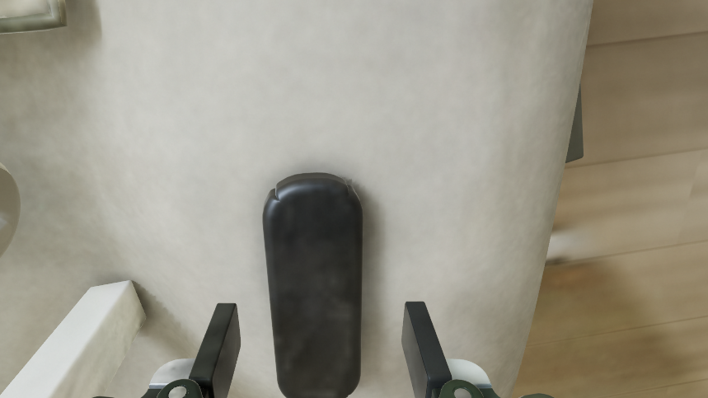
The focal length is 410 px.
Please report the distance between the fingertips and the dark oblong remote at (314, 206). [inches] Digits only.
Answer: 1.7
How far is it from the fingertips to pixel (334, 32)? [inches] Digits only.
Answer: 4.1
